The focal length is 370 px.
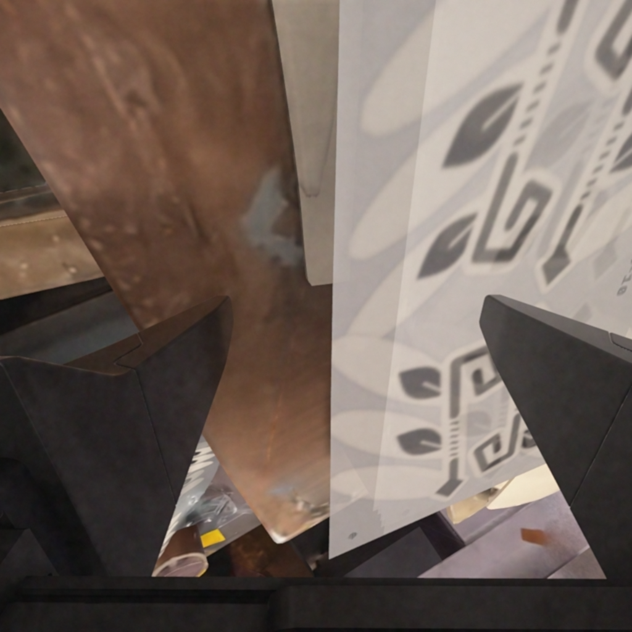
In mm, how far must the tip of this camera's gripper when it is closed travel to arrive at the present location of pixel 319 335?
42

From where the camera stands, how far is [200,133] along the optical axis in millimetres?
105

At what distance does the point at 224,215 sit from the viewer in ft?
0.388

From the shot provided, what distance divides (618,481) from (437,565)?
1.047 meters

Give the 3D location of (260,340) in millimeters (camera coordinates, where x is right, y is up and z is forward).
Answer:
(-22, -9, 145)

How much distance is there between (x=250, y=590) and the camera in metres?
0.043

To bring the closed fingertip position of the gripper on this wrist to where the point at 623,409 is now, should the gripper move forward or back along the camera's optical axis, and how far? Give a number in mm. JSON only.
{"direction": "back", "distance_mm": 49}

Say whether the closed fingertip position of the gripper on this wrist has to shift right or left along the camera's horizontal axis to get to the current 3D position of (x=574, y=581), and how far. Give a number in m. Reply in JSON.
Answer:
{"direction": "right", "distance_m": 0.018}

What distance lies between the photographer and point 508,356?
9.9 cm

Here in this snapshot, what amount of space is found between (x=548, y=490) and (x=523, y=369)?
1.014 feet

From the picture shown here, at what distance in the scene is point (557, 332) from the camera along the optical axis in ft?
0.266

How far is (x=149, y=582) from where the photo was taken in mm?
44

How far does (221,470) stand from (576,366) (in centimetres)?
65.7

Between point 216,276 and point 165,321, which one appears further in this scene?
point 216,276

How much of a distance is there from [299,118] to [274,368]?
9.2 cm

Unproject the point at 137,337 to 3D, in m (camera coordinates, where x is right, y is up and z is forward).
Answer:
(-0.038, -0.005, 0.078)

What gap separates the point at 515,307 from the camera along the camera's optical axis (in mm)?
97

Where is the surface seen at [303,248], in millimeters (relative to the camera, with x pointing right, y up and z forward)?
(-5, 24, 132)

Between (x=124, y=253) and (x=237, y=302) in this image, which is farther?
(x=237, y=302)

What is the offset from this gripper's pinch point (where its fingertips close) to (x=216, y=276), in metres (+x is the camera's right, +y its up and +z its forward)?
(-0.046, 0.012, 0.011)

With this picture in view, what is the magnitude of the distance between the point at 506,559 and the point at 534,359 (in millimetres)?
1049

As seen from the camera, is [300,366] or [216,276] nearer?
[216,276]

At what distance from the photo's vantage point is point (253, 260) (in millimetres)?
129

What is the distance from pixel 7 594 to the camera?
0.042 meters

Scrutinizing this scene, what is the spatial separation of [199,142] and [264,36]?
0.109ft

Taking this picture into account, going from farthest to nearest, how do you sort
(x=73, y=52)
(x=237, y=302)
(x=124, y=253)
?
(x=237, y=302) > (x=124, y=253) > (x=73, y=52)

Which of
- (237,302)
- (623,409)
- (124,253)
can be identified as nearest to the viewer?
(623,409)
